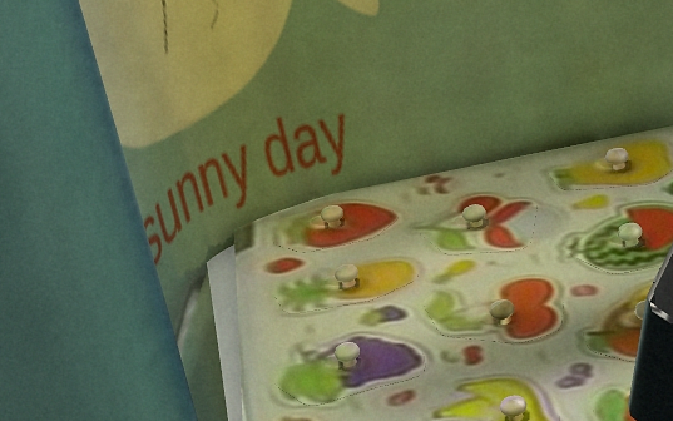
**Which is nearest the camera out of the spot at (211, 94) and the spot at (559, 384)?
[A] the spot at (559, 384)
[B] the spot at (211, 94)**
[A]

**Guess how far the fruit peg puzzle board located at (262, 353) is from the lens.
[A] 2199 millimeters
[B] 1106 millimeters**
[B]

**depth from camera for the spot at (277, 300)
[A] 1147 millimeters
[B] 356 millimeters
[C] 198 millimeters
[D] 639 millimeters**
[A]

**Taking 2300 millimeters as the threshold, is the spot at (104, 34) beyond it from the camera?
[A] No
[B] Yes**
[A]

